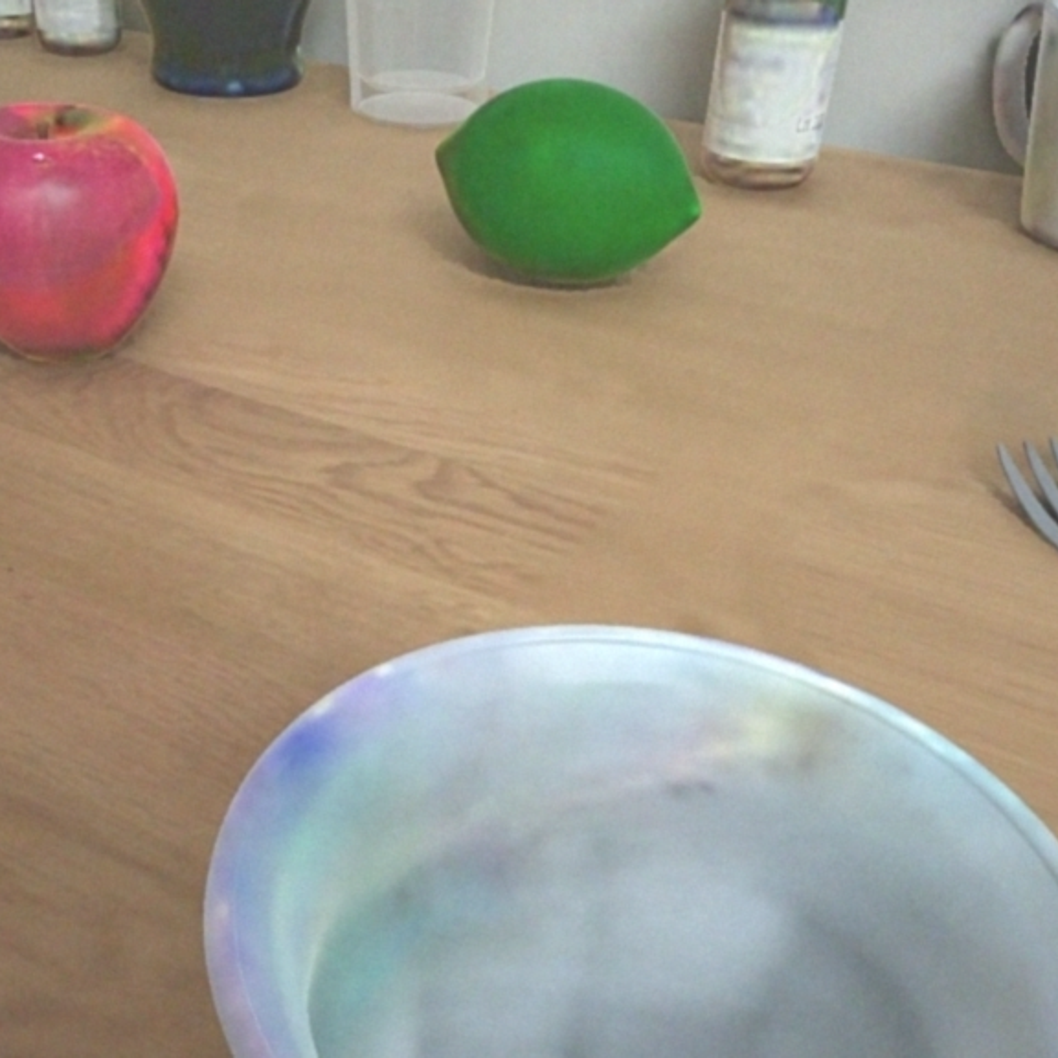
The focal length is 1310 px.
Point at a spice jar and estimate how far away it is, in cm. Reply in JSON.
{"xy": [754, 147], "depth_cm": 54.3}
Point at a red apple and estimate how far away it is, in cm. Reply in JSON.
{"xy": [65, 201], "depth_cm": 35.7}
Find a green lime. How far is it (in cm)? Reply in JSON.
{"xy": [557, 138], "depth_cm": 42.0}
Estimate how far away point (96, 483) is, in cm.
34.3
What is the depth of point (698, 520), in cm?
33.3
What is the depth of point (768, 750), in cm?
15.2
